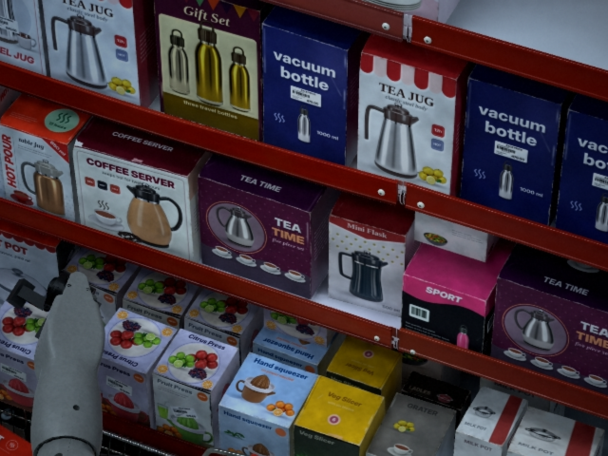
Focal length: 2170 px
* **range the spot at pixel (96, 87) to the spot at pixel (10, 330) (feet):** 1.6
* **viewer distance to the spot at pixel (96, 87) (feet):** 10.9
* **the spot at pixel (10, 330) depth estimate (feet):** 11.8
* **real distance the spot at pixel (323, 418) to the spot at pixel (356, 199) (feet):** 1.3
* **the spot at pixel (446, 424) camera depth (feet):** 11.7
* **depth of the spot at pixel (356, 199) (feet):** 11.1
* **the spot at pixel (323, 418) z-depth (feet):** 11.6
